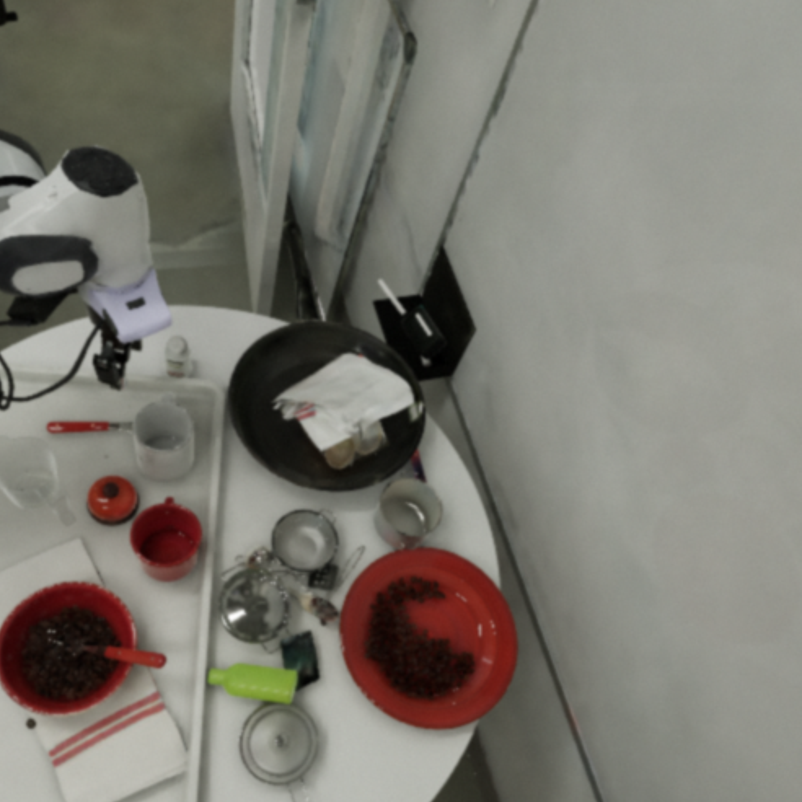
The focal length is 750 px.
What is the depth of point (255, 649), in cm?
102.8
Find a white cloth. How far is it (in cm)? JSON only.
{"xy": [349, 398], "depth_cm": 113.3}
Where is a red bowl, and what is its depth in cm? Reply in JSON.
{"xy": [13, 633], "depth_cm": 93.0}
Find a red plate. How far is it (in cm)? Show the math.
Pixel: (475, 605)
Opposite edges: (386, 554), (471, 723)
Apparent size = sqrt((471 - 386)^2 + (723 - 554)^2) = 189 px
Physical size: about 26.0 cm
Distance = focal length * physical size / apparent size = 750 * 26.0 / 189 = 103.2 cm
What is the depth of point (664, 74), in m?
0.844
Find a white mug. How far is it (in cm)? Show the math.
Pixel: (170, 460)
Opposite edges: (163, 393), (163, 482)
Apparent size = 482 - 393 = 89 px
Physical size: about 12.9 cm
Distance = focal length * physical size / apparent size = 750 * 12.9 / 89 = 108.7 cm
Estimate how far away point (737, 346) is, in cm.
80.0
